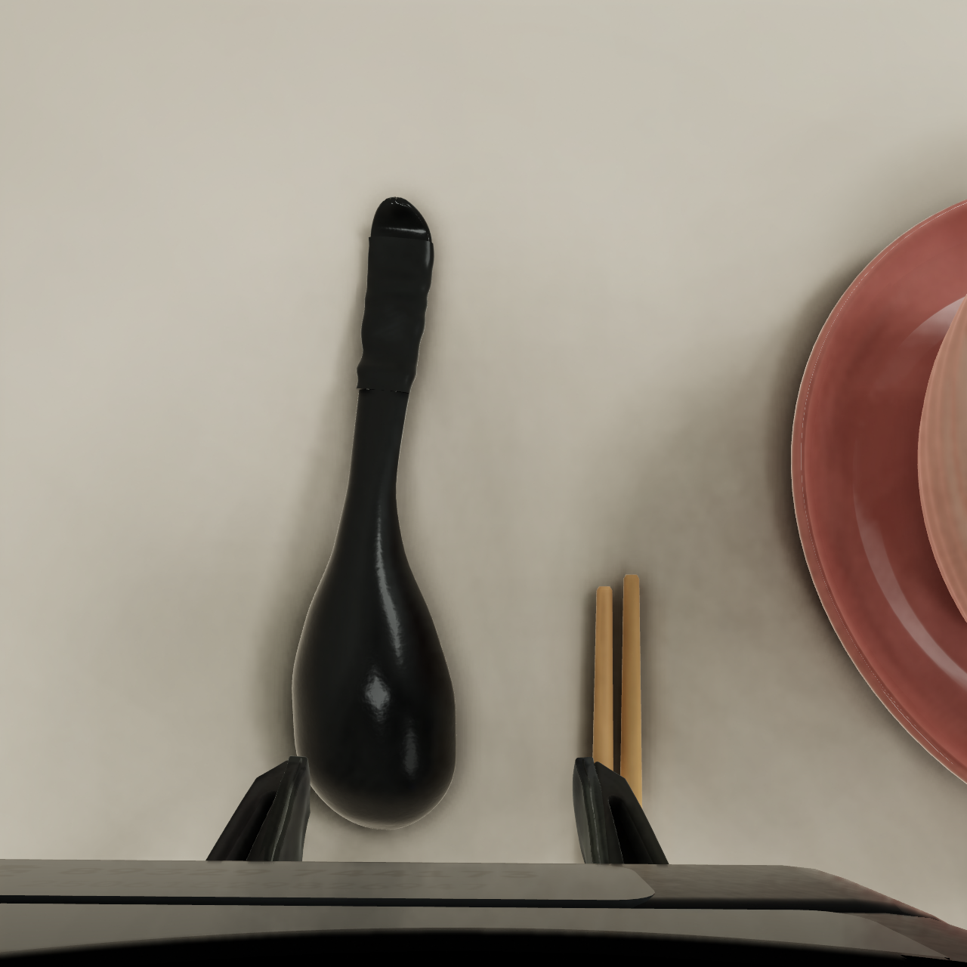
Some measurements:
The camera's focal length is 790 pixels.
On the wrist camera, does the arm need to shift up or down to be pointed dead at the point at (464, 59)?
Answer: up
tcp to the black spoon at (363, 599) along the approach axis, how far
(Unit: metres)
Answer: 0.047
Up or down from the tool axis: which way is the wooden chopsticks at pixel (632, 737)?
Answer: down
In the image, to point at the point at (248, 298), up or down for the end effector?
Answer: up
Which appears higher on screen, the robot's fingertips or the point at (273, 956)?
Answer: the robot's fingertips
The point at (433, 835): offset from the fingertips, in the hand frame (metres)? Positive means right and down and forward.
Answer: [-0.005, +0.055, +0.034]
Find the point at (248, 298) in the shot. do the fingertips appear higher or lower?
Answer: lower
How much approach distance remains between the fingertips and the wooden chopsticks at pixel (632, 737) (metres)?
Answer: 0.045
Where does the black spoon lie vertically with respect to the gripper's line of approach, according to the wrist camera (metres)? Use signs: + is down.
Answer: -0.006
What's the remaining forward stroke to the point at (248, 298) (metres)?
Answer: 0.125
